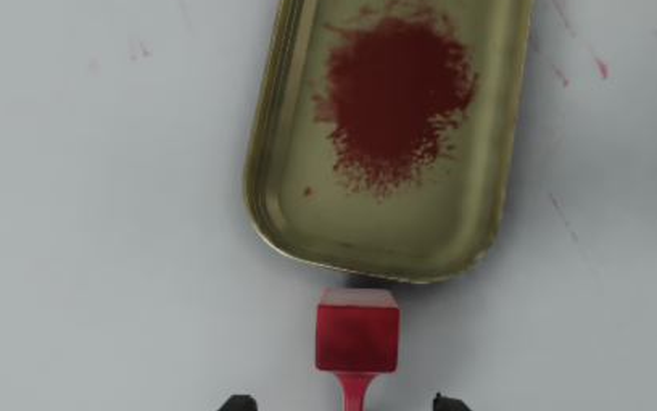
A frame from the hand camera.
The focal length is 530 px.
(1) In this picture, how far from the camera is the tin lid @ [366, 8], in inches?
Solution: 8 inches.
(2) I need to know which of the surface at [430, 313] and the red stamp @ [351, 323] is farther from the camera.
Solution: The surface at [430, 313].
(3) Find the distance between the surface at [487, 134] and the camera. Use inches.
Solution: 7 inches.
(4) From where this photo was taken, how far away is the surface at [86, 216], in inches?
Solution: 7 inches.
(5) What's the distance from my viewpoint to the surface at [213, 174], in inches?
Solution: 7 inches.
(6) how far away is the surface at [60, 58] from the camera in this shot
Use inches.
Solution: 8 inches.
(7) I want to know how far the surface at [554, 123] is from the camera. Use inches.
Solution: 7 inches.
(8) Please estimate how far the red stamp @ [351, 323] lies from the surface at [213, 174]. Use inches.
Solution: 3 inches.
